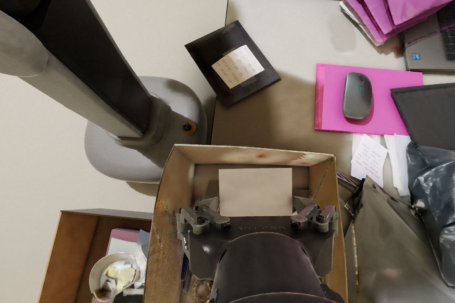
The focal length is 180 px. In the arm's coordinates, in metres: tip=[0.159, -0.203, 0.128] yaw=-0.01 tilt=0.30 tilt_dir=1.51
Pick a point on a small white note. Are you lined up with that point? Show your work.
Small white note: at (371, 157)
Where the gripper would land: (252, 197)
Gap right in the image ≈ 0.239 m
Gap up in the image ≈ 0.076 m
Image right, in the arm's axes = (cos(yaw), sin(yaw)) = (cos(-0.01), sin(-0.01)) = (1.000, -0.010)
Image up, in the arm's axes = (-sin(yaw), cos(yaw)) = (0.010, 1.000)
Move = gap right * image right + gap up * image up = 0.239 * (1.000, -0.010) + 0.076 * (0.010, 1.000) = (0.240, 0.074) m
New position = tip + move = (0.159, -0.203) + (0.240, 0.074) = (0.399, -0.129) m
Length of the move = sqrt(0.240^2 + 0.074^2) = 0.251 m
Lined up (within 0.02 m)? 0.251 >= 0.02, so no
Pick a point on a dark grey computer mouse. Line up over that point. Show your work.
Dark grey computer mouse: at (355, 106)
Where the gripper would land: (252, 197)
Gap right in the image ≈ 0.203 m
Gap up in the image ≈ 0.172 m
Image right, in the arm's axes = (cos(yaw), sin(yaw)) = (cos(-0.01), sin(-0.01)) = (1.000, -0.010)
Image up, in the arm's axes = (-sin(yaw), cos(yaw)) = (0.010, 1.000)
Move = gap right * image right + gap up * image up = 0.203 * (1.000, -0.010) + 0.172 * (0.010, 1.000) = (0.205, 0.170) m
New position = tip + move = (0.159, -0.203) + (0.205, 0.170) = (0.364, -0.033) m
Length of the move = sqrt(0.205^2 + 0.170^2) = 0.266 m
Already lined up (within 0.02 m)? 0.266 >= 0.02, so no
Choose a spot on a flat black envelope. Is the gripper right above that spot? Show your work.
Flat black envelope: at (240, 70)
Where the gripper would land: (252, 197)
Gap right in the image ≈ -0.021 m
Gap up in the image ≈ 0.264 m
Image right, in the arm's axes = (cos(yaw), sin(yaw)) = (cos(-0.01), sin(-0.01)) = (1.000, -0.010)
Image up, in the arm's axes = (-sin(yaw), cos(yaw)) = (0.010, 1.000)
Move = gap right * image right + gap up * image up = -0.021 * (1.000, -0.010) + 0.264 * (0.010, 1.000) = (-0.018, 0.264) m
New position = tip + move = (0.159, -0.203) + (-0.018, 0.264) = (0.141, 0.061) m
Length of the move = sqrt((-0.018)^2 + 0.264^2) = 0.265 m
Lined up (within 0.02 m)? 0.265 >= 0.02, so no
